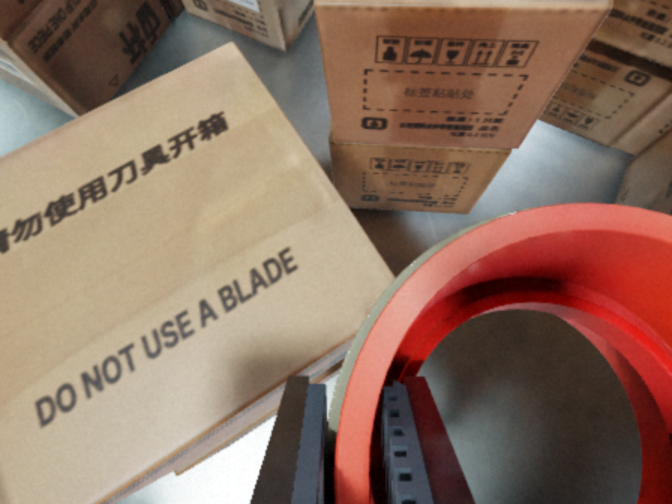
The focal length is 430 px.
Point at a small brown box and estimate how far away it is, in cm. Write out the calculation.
Position in the image: (435, 171)
Edge pixels: (331, 162), (487, 187)
Apparent span = √((487 - 331)² + (187 - 162)²) = 158 px
Actual span ≈ 12.9 cm
Distance from the camera = focal length · actual span / apparent span = 430 · 12.9 / 158 = 35.1 cm
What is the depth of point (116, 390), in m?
0.142
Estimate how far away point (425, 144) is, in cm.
29.9
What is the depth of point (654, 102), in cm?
36.6
